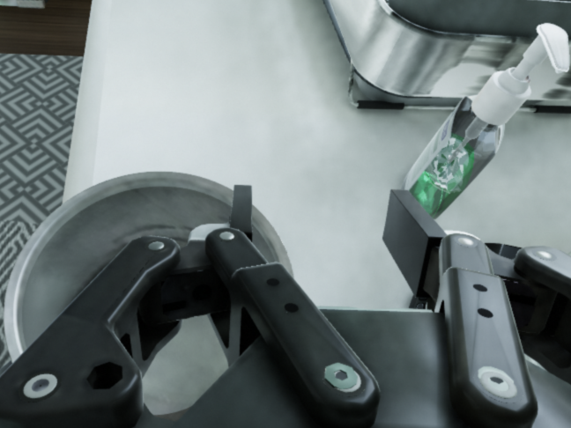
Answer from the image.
**The soap pump bottle at (436, 175) and the spot at (344, 362): which is further from the camera?**
the soap pump bottle at (436, 175)

**The spot at (14, 130) and the spot at (506, 64): which is further from the camera?**
the spot at (14, 130)

**The dish rack at (441, 47) and the spot at (418, 387): which is further from the camera?**
the dish rack at (441, 47)

**The spot at (208, 300) and the spot at (360, 373): which is further from the camera?**
the spot at (208, 300)

**distance camera the spot at (413, 107)**
48.5 cm

**Measure how far the dish rack at (441, 47) and the soap pump bottle at (436, 175) are from each other.**
11.1 cm

